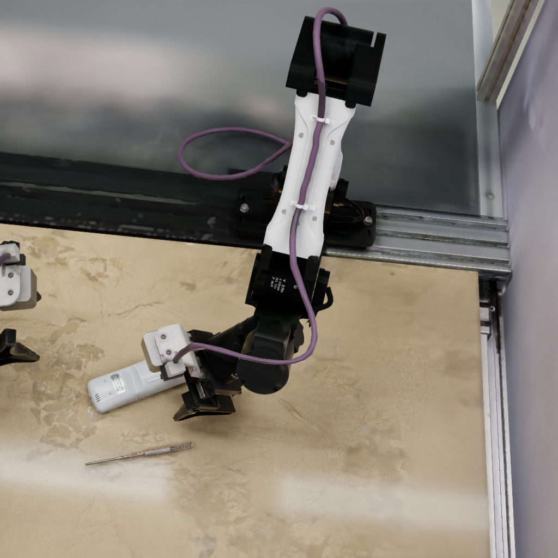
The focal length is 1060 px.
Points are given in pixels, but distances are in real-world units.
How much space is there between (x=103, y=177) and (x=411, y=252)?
0.453m

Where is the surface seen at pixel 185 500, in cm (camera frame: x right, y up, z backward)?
(-11.4, -27.1, -129.4)

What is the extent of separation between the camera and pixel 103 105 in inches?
62.14

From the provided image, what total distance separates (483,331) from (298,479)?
348mm

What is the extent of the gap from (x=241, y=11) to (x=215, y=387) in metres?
0.735

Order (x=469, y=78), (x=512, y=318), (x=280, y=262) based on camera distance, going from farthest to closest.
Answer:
1. (x=469, y=78)
2. (x=512, y=318)
3. (x=280, y=262)

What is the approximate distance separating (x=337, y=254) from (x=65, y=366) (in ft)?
1.336

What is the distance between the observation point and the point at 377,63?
3.620ft

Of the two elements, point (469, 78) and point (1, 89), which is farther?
point (469, 78)

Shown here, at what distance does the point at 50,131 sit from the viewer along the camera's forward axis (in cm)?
154.5

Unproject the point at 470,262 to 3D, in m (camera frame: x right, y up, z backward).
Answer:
(0.273, 0.024, -1.507)

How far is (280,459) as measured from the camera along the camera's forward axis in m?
1.333

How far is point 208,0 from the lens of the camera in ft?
5.593

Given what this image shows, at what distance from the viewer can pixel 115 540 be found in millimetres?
1262

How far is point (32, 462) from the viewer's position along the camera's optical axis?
4.265ft

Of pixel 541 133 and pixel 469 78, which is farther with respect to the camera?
pixel 469 78

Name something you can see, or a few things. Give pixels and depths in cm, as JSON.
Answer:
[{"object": "white remote control", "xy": [116, 389], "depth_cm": 133.6}]

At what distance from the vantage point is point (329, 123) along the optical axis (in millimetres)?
1098
